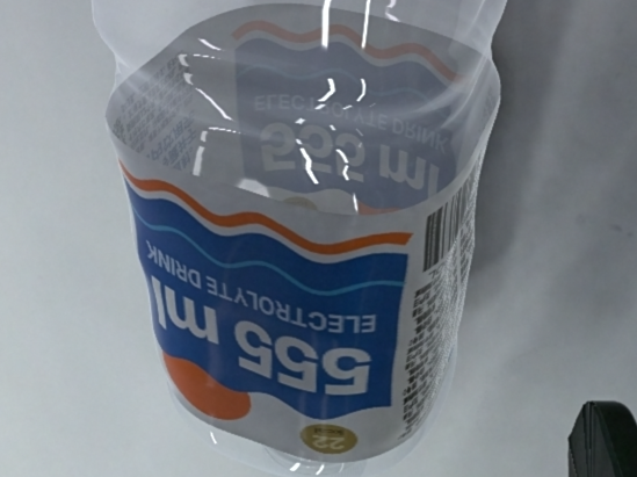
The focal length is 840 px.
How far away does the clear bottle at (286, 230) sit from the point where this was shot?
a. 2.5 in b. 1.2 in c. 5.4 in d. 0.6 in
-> c.
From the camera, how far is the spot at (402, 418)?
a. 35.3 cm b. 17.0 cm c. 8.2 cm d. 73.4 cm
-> b.
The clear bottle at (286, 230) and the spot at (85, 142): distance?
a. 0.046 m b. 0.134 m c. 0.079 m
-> b.
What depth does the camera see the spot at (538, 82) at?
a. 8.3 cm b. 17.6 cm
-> b.
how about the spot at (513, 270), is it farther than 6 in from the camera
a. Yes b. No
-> a.
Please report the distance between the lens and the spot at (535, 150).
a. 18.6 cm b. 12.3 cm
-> a.
